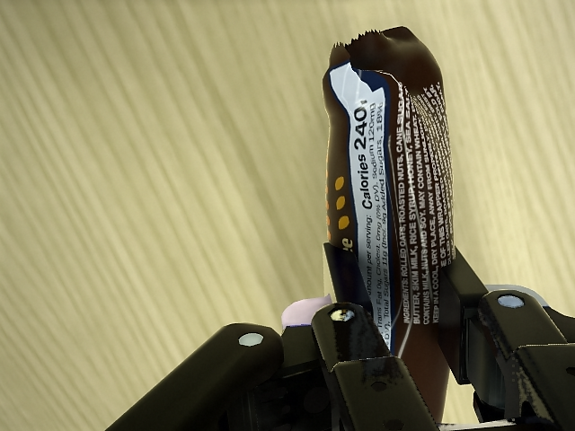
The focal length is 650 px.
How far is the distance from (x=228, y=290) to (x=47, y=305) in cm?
6.3

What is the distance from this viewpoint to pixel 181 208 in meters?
0.218

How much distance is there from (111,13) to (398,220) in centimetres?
11.2

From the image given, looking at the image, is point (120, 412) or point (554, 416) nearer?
point (554, 416)

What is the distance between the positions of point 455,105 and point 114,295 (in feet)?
0.431

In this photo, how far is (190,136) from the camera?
0.210m

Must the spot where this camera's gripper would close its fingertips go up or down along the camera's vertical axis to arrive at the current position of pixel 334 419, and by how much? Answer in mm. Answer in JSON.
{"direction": "down", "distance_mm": 18}

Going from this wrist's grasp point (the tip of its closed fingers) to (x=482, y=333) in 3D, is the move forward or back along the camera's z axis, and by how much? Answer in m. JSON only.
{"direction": "back", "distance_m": 0.044}

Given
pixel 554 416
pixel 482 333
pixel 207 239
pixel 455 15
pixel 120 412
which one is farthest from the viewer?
pixel 120 412

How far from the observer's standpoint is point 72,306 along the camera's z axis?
228mm

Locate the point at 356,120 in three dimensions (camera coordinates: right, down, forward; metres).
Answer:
(0.015, -0.021, 0.144)

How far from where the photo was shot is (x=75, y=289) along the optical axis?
226 mm

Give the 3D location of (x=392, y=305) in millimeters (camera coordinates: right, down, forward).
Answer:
(25, 21, 156)

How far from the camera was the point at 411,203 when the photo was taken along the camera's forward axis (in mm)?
144

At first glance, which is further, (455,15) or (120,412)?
(120,412)

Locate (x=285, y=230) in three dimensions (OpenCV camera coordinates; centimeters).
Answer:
(-0.1, 0.5, 22.2)

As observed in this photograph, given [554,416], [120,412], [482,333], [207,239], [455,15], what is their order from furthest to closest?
[120,412] > [207,239] > [455,15] > [482,333] > [554,416]

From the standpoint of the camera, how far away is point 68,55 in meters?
0.200

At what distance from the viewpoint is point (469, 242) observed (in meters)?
0.226

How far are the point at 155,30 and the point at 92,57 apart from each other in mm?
21

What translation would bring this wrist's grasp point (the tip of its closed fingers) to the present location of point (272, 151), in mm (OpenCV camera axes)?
(-31, -36, 40)

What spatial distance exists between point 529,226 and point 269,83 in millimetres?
102

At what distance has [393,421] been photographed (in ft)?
0.293

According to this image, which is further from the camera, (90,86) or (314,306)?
(90,86)

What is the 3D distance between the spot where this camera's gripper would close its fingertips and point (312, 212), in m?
0.053

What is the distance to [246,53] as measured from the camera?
202 mm

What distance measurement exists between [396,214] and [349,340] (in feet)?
0.127
